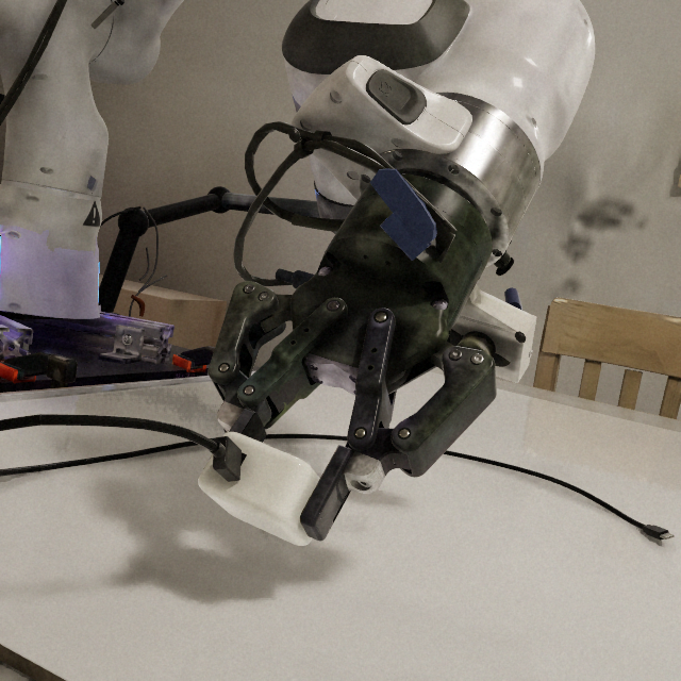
Tell me how far into the scene the white charger near (x=279, y=490) sits, measured from the camera. Measure in m. No need to be exact. Format: JSON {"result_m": 0.3}
does the black cable near (x=148, y=425) exceed 0.5 m in distance from the camera
Format: JSON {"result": false}
From the viewpoint of this shot, is the point at (x=623, y=483) under 0.4 m away? Format: JSON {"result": false}
distance from camera to the point at (x=535, y=283)? Measure in m. No need to be exact. Format: JSON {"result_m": 2.1}
Distance, the black cable near (x=148, y=425) to the point at (x=605, y=349)? Measure in m. No need to be exact. Format: JSON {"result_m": 1.1}
how much farther is the point at (x=605, y=349) compared to the point at (x=327, y=630)
Measure in m. No need to be exact. Format: JSON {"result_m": 1.0}
Please determine how far apart the point at (x=636, y=314) and the white charger near (x=279, y=490) are. Measure in m. No need to be exact. Format: JSON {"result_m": 1.1}
Is the point at (x=636, y=314) less than 0.73 m from the camera? Format: JSON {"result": false}
